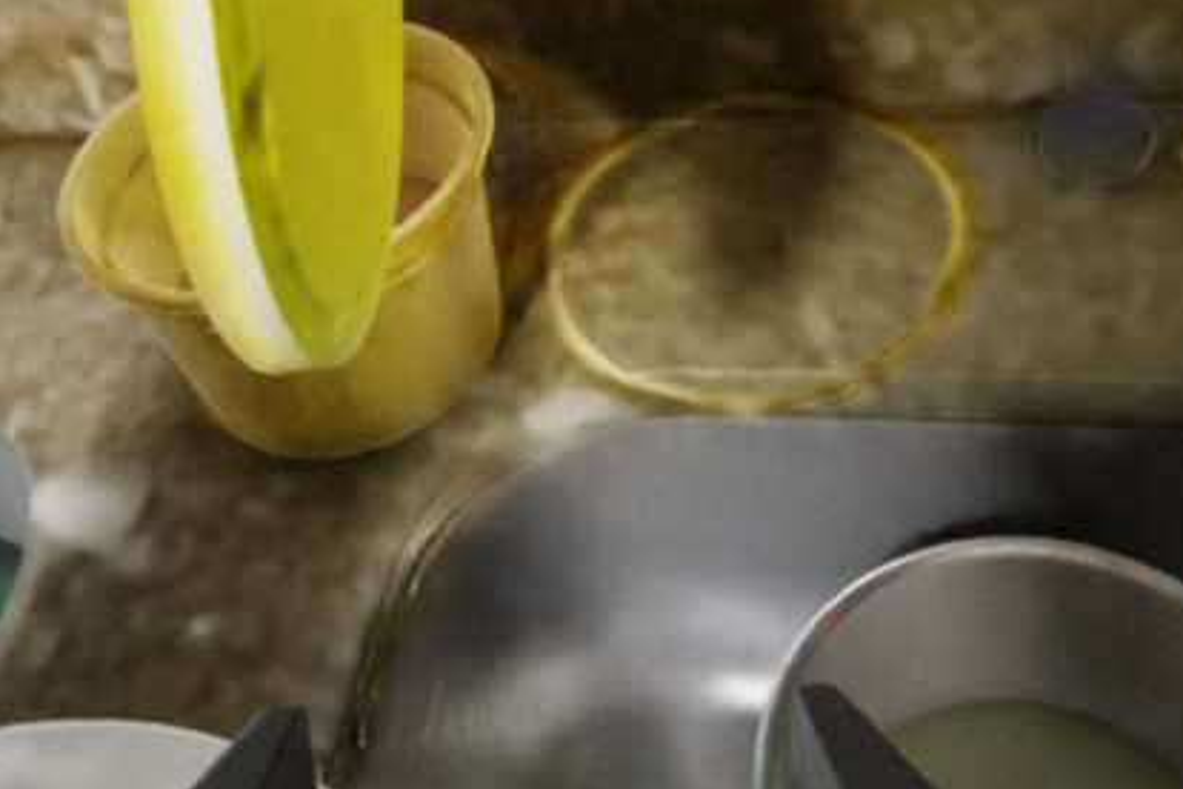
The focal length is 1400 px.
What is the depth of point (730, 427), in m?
0.39
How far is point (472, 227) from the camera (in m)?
0.36
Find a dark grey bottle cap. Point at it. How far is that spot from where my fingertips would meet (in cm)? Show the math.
Where the fingertips would meet: at (553, 759), depth ≈ 10.5 cm
Dark grey bottle cap: at (1087, 127), depth ≈ 40.8 cm
Forward = object depth - fingertip depth = 40.8 - 10.5 = 30.3 cm
Right of the fingertips ≈ 14.9 cm
Down from the fingertips ≈ -6.3 cm
Straight-line distance = sqrt(forward^2 + right^2 + down^2) = sqrt(30.3^2 + 14.9^2 + (-6.3)^2) = 34.3 cm
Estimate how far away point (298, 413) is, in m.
0.36
